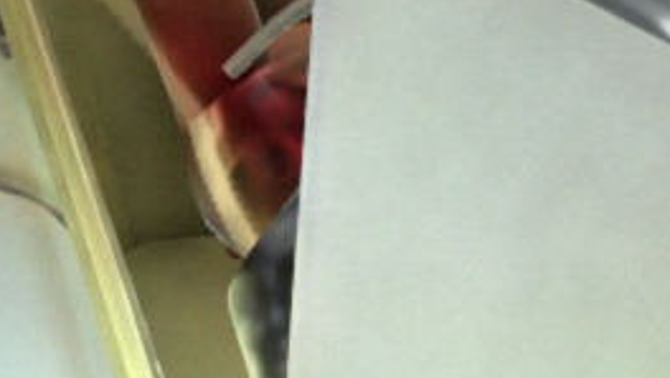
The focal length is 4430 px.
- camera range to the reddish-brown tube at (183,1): 61.9 cm
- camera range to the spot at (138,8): 62.5 cm
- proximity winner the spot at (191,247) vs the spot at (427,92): the spot at (427,92)
